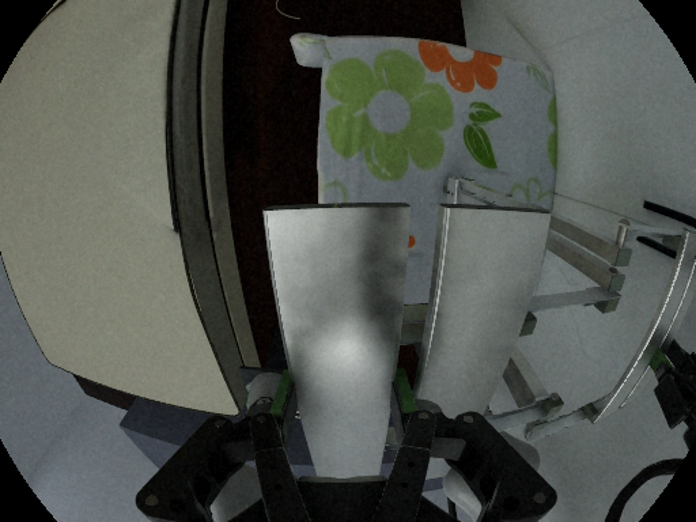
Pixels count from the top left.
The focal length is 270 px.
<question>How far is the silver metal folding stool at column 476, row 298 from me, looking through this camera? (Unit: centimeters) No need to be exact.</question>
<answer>11 centimeters.</answer>
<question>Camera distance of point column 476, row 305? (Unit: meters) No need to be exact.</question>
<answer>0.11 meters.</answer>
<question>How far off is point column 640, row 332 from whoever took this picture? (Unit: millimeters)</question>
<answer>267 millimeters.</answer>
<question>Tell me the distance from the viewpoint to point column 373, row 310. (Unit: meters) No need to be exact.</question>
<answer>0.11 meters.</answer>
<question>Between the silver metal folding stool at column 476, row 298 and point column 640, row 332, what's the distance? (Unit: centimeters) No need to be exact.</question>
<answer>52 centimeters.</answer>
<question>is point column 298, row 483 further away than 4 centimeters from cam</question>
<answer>Yes.</answer>
